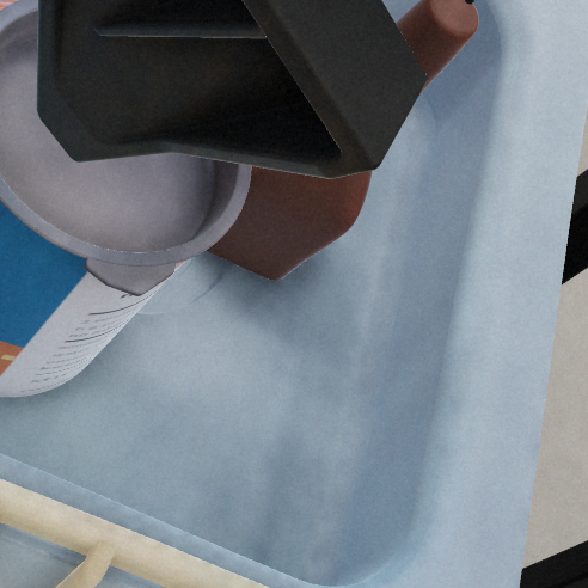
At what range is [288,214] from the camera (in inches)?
15.09

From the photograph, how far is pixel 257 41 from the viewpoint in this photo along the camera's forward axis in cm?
21.3

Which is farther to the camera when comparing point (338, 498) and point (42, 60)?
point (338, 498)

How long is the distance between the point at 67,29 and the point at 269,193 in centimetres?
15.0

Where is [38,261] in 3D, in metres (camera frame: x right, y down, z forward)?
(-0.053, -0.007, 0.300)

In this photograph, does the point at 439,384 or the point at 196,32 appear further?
the point at 439,384

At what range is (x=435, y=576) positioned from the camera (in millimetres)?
332

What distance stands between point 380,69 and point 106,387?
193 millimetres

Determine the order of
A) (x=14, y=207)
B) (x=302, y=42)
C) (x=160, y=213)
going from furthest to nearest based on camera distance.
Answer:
(x=160, y=213)
(x=14, y=207)
(x=302, y=42)

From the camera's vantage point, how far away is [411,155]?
46.0cm

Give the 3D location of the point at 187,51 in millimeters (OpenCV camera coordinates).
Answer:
(-16, -37, 222)

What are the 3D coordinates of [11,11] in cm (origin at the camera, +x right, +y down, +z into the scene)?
(-6.0, -6.0, 30.8)

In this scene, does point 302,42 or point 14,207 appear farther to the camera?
point 14,207

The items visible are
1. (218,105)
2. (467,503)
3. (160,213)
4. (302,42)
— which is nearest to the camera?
(302,42)

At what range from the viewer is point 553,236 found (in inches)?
15.64

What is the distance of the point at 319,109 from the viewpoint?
19.2cm

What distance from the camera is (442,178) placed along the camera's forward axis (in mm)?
434

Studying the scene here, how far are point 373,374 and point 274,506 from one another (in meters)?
0.053

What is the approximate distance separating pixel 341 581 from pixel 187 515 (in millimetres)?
43

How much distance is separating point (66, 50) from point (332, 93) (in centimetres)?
6.2

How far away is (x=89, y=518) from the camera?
0.289 metres

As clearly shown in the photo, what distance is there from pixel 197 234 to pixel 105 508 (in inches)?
2.46

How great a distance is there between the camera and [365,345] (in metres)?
0.420
